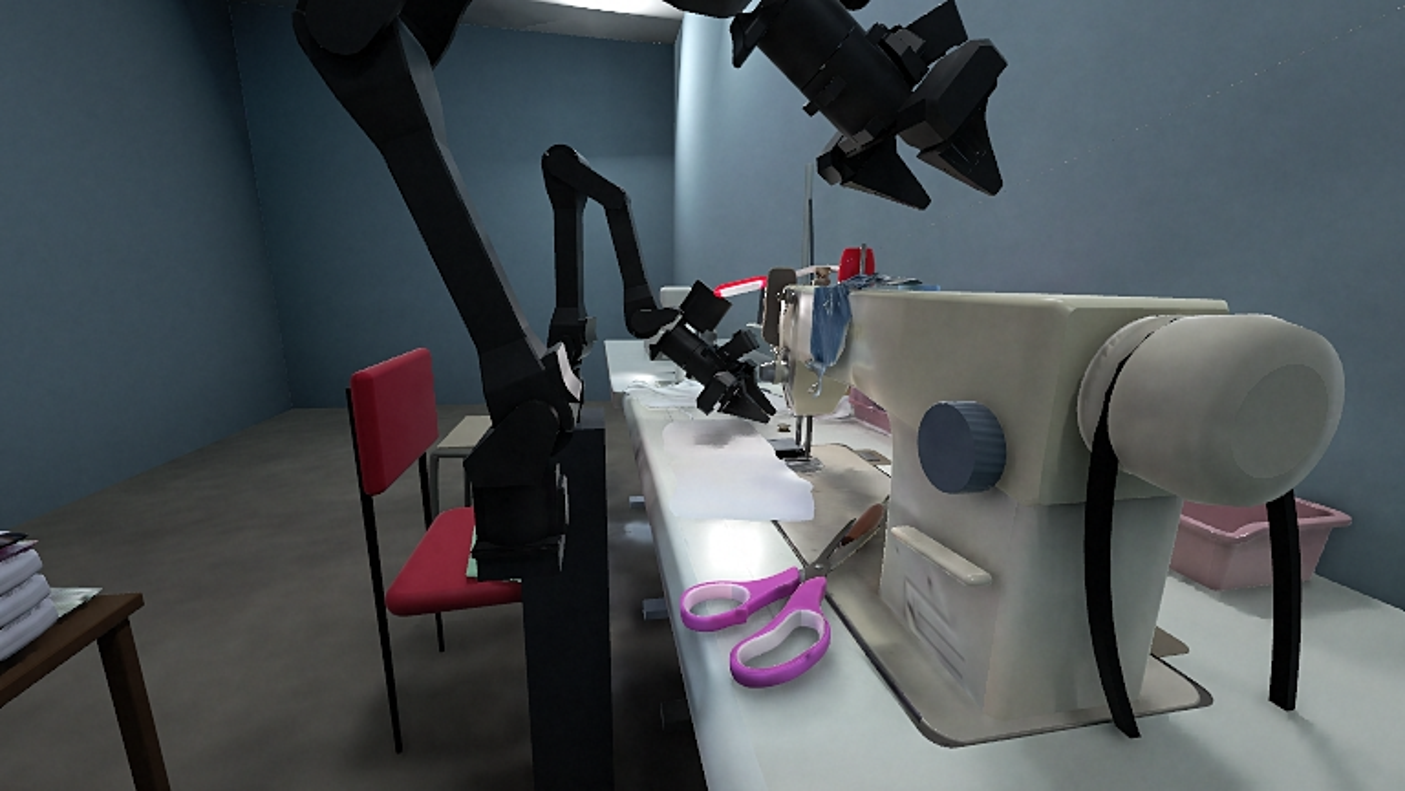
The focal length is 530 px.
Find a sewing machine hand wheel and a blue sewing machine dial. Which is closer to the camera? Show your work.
Sewing machine hand wheel: pixel (1215, 401), depth ≈ 19.0 cm
Blue sewing machine dial: pixel (957, 445), depth ≈ 27.3 cm
Depths: 19.0 < 27.3
Closer: sewing machine hand wheel
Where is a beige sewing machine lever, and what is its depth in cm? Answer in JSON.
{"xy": [968, 570], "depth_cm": 27.5}
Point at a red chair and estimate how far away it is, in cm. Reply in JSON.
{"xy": [388, 396], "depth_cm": 99.5}
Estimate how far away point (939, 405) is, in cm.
28.7
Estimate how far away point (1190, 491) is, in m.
0.206
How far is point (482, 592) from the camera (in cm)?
101.8
